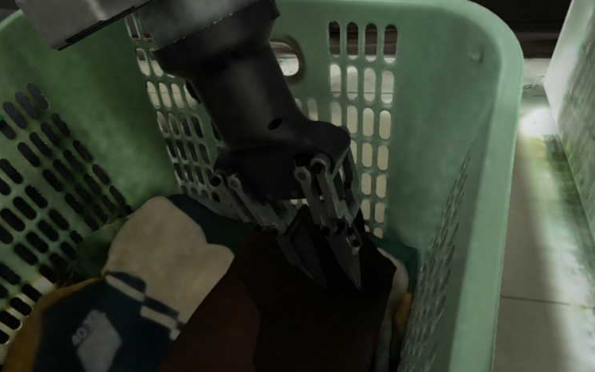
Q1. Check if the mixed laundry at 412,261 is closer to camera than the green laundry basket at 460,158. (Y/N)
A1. N

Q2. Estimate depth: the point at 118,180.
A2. 474 mm

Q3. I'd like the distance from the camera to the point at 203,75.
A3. 209 mm

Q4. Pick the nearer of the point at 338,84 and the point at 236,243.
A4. the point at 236,243

